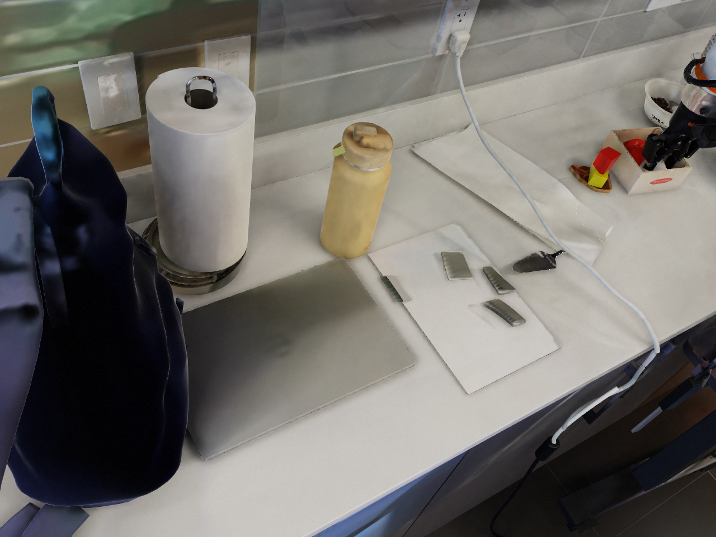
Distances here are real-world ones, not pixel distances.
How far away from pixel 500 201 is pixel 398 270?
0.935 ft

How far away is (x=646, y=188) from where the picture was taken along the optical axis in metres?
1.37

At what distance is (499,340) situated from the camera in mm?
1077

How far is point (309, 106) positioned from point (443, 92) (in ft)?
1.02

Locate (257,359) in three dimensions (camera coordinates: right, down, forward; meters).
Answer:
(-0.149, 0.135, 0.966)

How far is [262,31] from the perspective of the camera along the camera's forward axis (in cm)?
96.5

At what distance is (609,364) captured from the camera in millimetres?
1091

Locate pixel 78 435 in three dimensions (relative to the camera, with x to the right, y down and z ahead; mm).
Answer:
(-313, 186, 727)

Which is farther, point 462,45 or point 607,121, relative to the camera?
point 607,121

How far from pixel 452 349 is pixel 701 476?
1366 millimetres

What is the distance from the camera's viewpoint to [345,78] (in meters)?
1.13

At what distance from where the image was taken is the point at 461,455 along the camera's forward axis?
3.401 ft

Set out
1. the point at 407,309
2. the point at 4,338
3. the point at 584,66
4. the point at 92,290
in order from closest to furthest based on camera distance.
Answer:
the point at 4,338
the point at 92,290
the point at 407,309
the point at 584,66

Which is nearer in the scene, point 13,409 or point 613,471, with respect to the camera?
point 13,409

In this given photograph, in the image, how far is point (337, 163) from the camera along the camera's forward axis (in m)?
1.00

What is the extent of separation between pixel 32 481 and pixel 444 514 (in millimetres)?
1005

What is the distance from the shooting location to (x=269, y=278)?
1.08 meters
